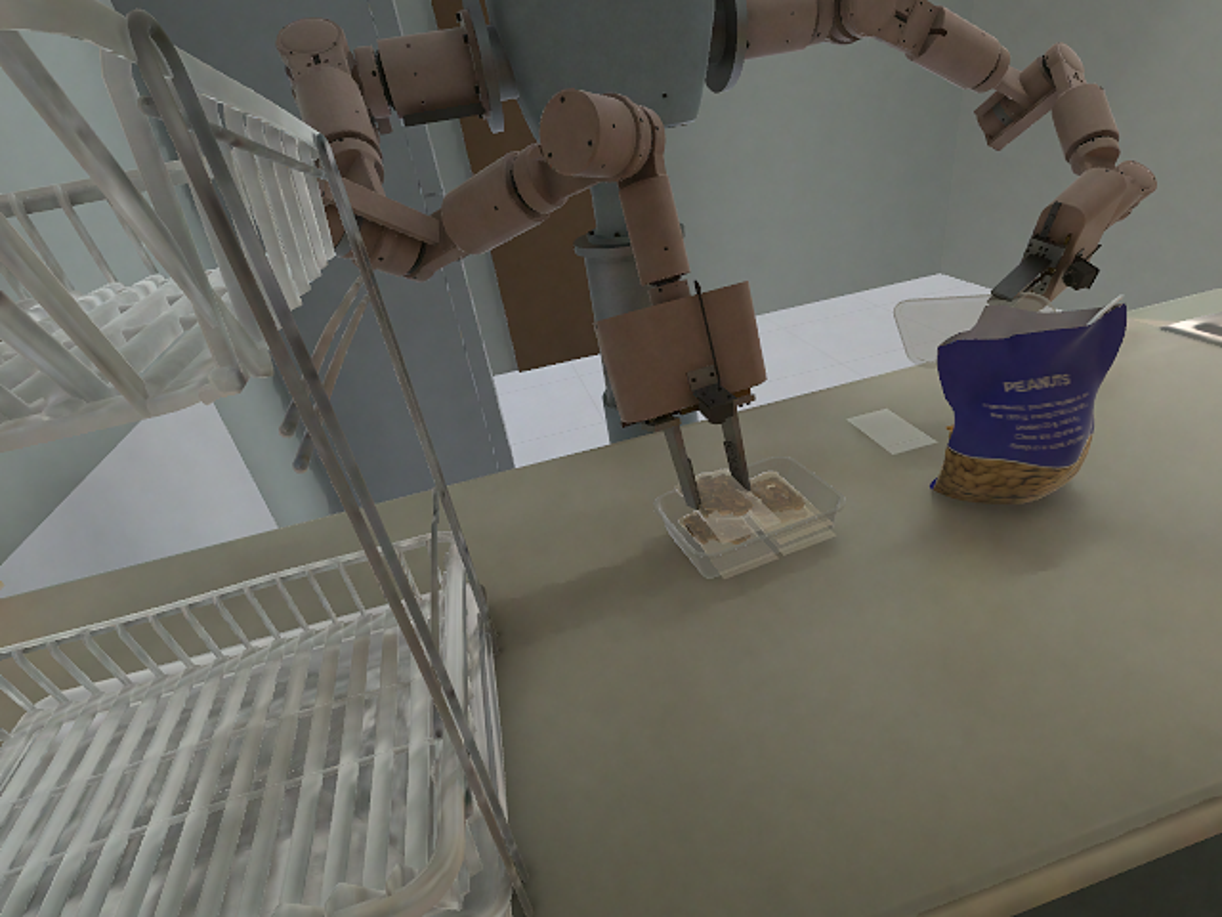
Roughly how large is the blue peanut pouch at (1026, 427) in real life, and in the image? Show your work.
True span ≈ 18.5 cm
Endpoints: (1022, 504), (1033, 311)
Apparent span = √((1033 − 1022)² + (504 − 311)²) = 193 px
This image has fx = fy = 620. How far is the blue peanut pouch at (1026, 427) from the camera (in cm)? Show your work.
Depth = focal length × true span / apparent span = 620 × 18.5 / 193 = 59.4 cm
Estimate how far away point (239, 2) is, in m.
1.488
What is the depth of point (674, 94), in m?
0.864
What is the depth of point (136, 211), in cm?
16.3
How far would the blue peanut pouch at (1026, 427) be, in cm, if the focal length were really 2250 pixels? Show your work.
Depth = focal length × true span / apparent span = 2250 × 18.5 / 193 = 215.7 cm
